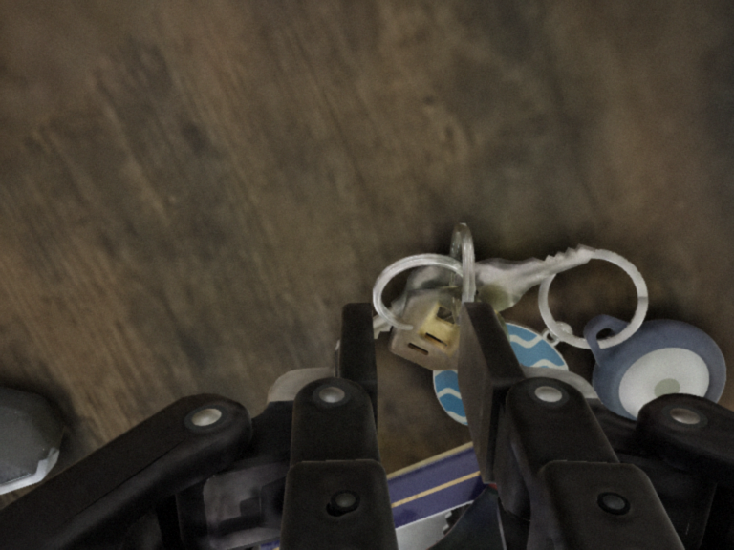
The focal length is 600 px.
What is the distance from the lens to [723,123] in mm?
160

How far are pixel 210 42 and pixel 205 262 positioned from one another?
0.213 feet

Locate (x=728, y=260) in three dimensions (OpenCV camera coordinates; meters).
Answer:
(0.104, -0.004, 0.173)

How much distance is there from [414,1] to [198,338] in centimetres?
12.2

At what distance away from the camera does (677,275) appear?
17.6 centimetres

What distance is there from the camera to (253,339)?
197mm

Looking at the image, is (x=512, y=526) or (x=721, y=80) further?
(x=721, y=80)

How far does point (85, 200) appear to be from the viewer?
18.5 cm

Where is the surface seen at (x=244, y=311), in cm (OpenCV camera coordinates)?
(-4.0, 1.2, 19.3)

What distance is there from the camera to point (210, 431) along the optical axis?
0.085 meters

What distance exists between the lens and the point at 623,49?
0.156 m

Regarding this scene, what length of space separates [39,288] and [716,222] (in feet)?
0.686

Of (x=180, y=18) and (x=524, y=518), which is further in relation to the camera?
(x=180, y=18)

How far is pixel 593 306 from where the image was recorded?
7.16 inches

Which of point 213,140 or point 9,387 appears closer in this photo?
point 213,140

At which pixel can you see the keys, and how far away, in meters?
(447, 291), 0.177 meters

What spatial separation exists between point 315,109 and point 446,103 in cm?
3.7

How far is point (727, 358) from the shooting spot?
18.4 cm
